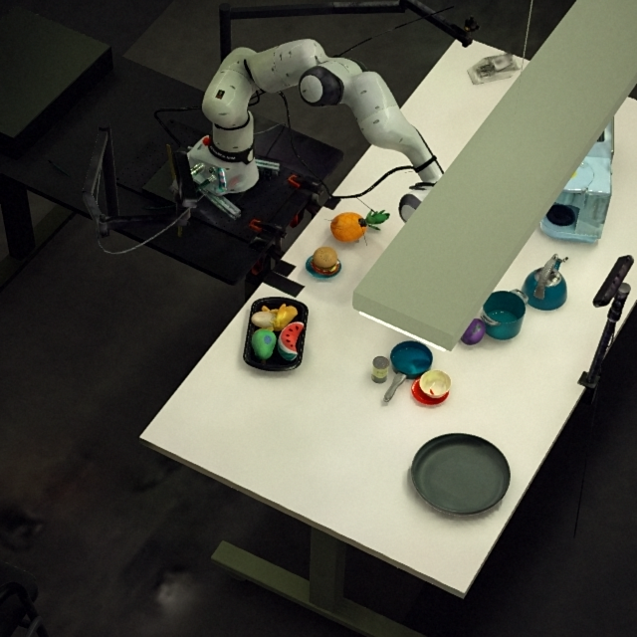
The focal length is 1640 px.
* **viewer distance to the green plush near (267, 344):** 4.3 m
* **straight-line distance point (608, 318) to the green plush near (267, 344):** 0.9 m
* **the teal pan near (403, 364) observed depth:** 4.3 m
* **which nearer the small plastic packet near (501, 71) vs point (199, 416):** Point (199, 416)
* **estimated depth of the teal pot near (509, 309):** 4.4 m
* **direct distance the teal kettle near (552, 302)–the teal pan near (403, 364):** 0.5 m
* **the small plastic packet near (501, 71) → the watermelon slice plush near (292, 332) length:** 1.3 m
